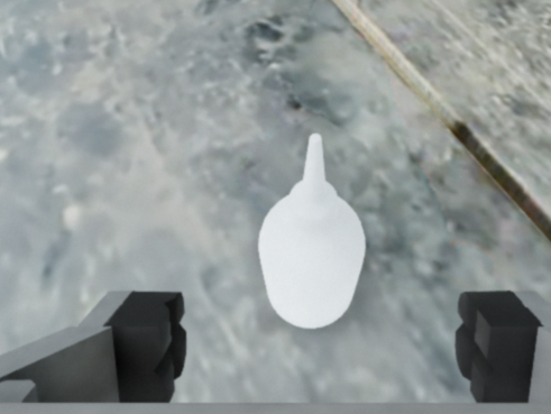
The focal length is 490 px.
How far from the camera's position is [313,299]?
0.447 feet

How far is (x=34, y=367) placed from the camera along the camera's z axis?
7.7cm

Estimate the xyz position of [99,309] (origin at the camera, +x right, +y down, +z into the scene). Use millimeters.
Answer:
(-33, 19, 94)

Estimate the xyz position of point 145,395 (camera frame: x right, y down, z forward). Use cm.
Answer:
(-2.4, 3.4, 9.2)

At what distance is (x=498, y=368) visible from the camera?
0.09 m

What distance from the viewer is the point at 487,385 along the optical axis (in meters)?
0.09

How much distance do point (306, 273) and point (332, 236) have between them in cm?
1.2

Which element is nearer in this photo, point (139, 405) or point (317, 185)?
point (139, 405)

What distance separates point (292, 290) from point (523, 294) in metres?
0.06

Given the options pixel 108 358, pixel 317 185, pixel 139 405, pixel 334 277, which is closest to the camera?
pixel 139 405

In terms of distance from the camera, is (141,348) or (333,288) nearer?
(141,348)

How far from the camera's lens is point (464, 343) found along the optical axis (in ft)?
0.33

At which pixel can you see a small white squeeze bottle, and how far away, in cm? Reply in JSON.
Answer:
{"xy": [304, 294], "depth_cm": 13.4}

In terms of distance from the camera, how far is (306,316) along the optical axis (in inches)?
5.97

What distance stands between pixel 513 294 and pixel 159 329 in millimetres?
68

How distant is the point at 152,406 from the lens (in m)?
0.05

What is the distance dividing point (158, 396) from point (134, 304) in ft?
0.06

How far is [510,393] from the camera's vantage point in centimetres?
8.8
